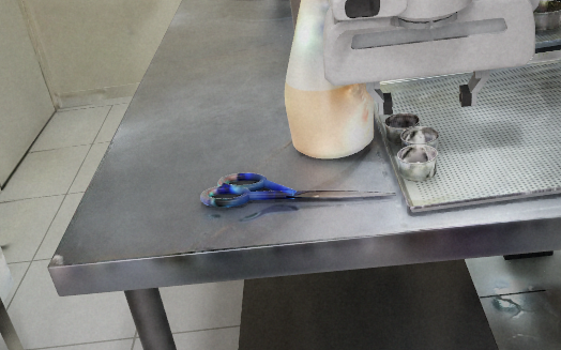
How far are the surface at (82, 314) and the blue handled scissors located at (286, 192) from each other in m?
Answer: 1.525 meters
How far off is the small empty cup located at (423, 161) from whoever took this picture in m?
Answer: 0.738 meters
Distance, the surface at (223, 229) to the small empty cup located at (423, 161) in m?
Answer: 0.234 meters
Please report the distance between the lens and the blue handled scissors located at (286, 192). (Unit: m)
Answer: 0.718 meters
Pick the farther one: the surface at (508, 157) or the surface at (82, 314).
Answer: the surface at (82, 314)
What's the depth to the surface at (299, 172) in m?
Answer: 0.770 meters
